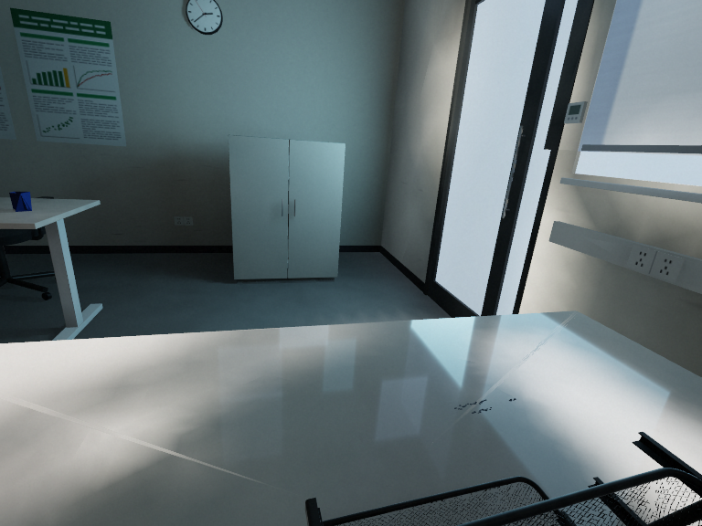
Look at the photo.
1. Could you check which is nearer to the camera, the spot at pixel <555, 488> or the spot at pixel <85, 512>?
the spot at pixel <85, 512>
2. Could you check which is nearer to the camera, the spot at pixel <511, 361> or the spot at pixel <234, 412>?
the spot at pixel <234, 412>
3. Could you check which is nearer to the camera, the spot at pixel <390, 503> or the spot at pixel <566, 221>?
the spot at pixel <390, 503>
4. From the spot at pixel <555, 488>, how far is the spot at pixel <85, 512>? Write numbers in words.
sixty centimetres
5. How far is the spot at pixel <682, 211> from me, looking through this camera? Write numbers in words.
one hundred eighteen centimetres
6. Tell me the distance between the spot at pixel <234, 412> and the spot at pixel <566, 221>. Write numbers in words.
one hundred sixty-six centimetres
